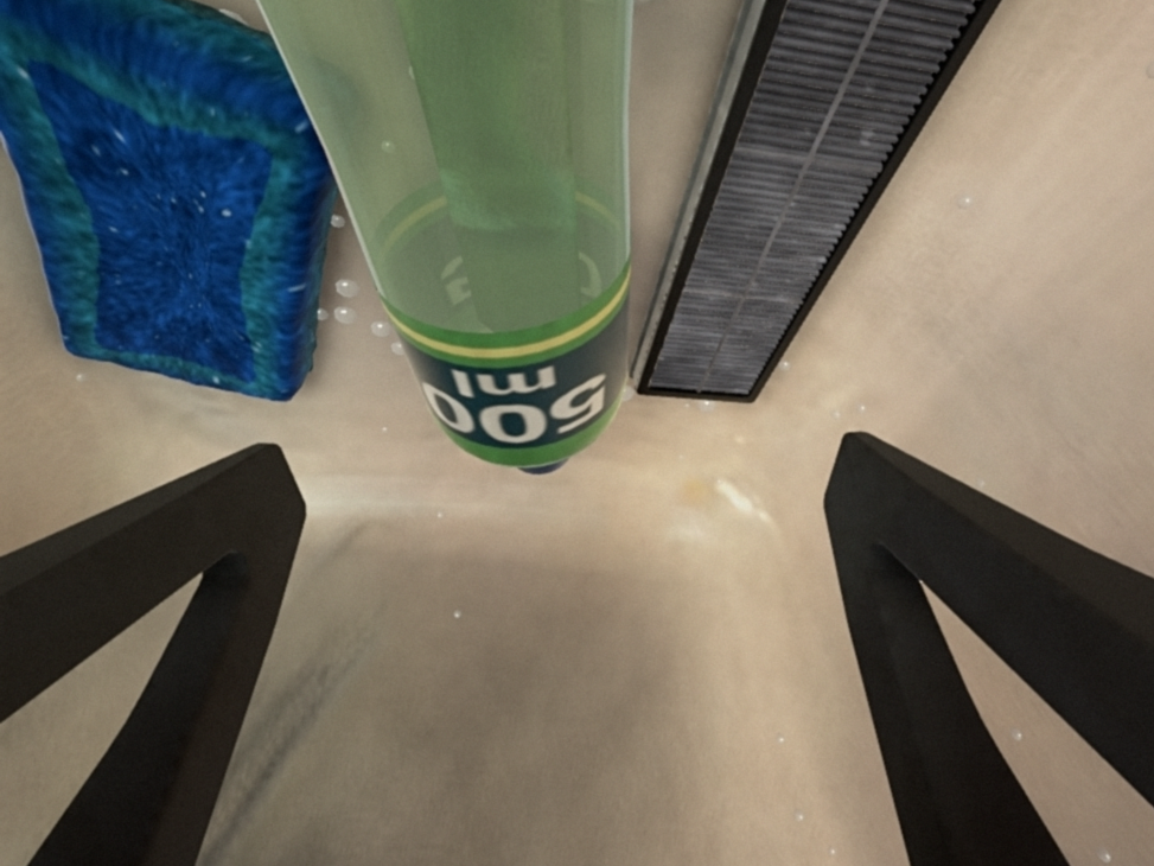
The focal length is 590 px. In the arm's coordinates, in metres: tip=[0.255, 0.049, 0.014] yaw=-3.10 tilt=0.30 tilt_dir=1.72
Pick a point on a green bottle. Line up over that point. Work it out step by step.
Green bottle: at (505, 273)
Where the gripper would land: (562, 261)
Error right in the picture ≈ -0.011 m
Error up in the picture ≈ 0.000 m
Picture right, in the arm's axes = (cos(yaw), sin(yaw)) = (cos(-3.10), sin(-3.10)) = (-0.999, -0.042)
Picture up, in the arm's axes = (-sin(yaw), cos(yaw)) = (0.042, -0.999)
Move = error right × picture right + error up × picture up = -0.011 × (-0.999, -0.042) + 0.000 × (0.042, -0.999) = (0.011, 0.000) m
Target = tip + move = (0.255, 0.049) + (0.011, 0.000) = (0.266, 0.049) m
Distance to move = √(0.011² + 0.000²) = 0.011 m
Lined up before the move (within 0.02 m)? 0.011 < 0.02, so yes
